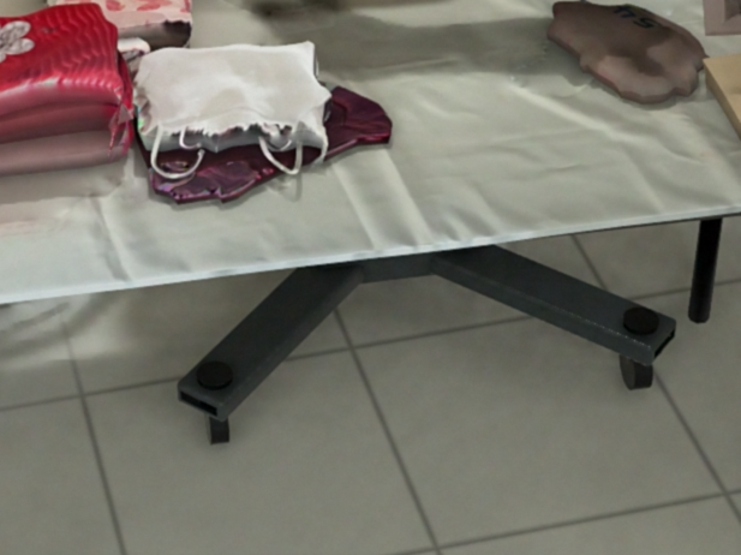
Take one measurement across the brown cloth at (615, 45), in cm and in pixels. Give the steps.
Actual span ~ 21.8 cm
Edge pixels: (553, 17), (698, 83)
Apparent span = sqrt((698 - 553)**2 + (83 - 17)**2) = 159 px
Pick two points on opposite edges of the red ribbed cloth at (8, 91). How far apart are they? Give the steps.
Actual span ~ 17.2 cm
Edge pixels: (5, 144), (14, 16)
Apparent span = sqrt((14 - 5)**2 + (144 - 16)**2) = 128 px
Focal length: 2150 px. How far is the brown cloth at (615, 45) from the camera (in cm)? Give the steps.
Depth = focal length * actual span / apparent span = 2150 * 21.8 / 159 = 294.8 cm
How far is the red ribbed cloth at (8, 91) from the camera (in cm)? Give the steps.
Depth = focal length * actual span / apparent span = 2150 * 17.2 / 128 = 288.9 cm
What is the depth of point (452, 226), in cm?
257.8
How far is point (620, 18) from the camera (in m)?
2.867
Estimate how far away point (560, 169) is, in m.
2.657
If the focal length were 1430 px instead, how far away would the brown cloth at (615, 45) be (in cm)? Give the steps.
Depth = focal length * actual span / apparent span = 1430 * 21.8 / 159 = 196.1 cm
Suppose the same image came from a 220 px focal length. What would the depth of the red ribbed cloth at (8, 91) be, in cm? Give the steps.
Depth = focal length * actual span / apparent span = 220 * 17.2 / 128 = 29.6 cm
